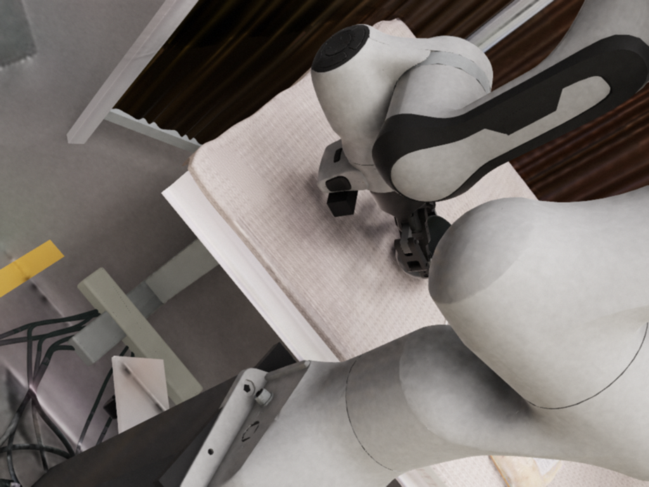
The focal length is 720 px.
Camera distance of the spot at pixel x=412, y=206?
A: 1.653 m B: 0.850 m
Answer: B
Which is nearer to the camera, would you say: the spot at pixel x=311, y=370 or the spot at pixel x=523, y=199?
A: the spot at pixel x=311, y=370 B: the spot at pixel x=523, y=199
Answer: B
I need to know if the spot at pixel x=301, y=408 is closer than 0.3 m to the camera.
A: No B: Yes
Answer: A
